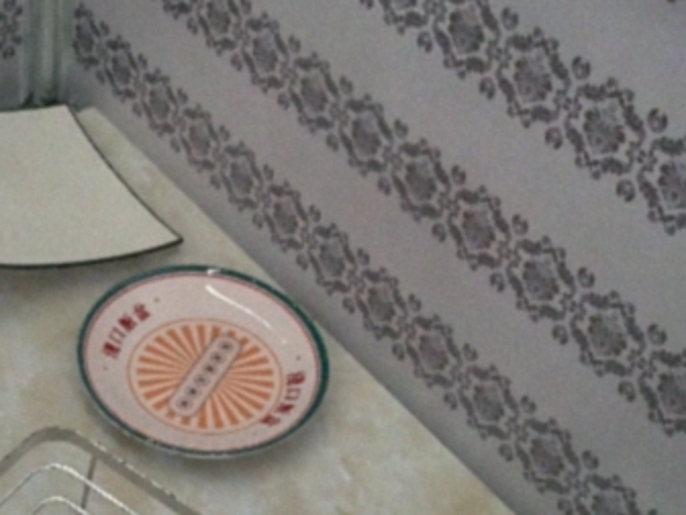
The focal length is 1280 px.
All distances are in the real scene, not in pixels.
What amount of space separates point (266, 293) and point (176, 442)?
17.7 cm

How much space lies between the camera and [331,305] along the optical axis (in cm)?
108.7

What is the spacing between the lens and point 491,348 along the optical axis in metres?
0.960

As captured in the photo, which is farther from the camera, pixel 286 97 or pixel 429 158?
pixel 286 97

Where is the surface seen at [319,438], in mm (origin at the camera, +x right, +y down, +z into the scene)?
(-19, 143, 1017)

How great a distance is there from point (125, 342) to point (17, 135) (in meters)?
0.261

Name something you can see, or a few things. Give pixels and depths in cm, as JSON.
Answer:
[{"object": "white patterned plate", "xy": [225, 399], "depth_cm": 100.9}]

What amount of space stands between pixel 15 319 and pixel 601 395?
0.473m

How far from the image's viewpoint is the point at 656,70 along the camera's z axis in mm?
760

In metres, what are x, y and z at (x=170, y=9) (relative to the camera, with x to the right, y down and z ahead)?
(-0.150, -0.216, 1.099)

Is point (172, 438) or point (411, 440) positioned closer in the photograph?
point (172, 438)

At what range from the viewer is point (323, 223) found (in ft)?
3.458

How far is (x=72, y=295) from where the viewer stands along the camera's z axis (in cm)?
107.5

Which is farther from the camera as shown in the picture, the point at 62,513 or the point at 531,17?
the point at 62,513

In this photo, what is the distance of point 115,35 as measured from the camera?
3.870ft

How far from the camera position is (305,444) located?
1010 mm

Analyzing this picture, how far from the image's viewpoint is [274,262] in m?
1.126

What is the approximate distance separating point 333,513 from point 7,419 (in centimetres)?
25.9
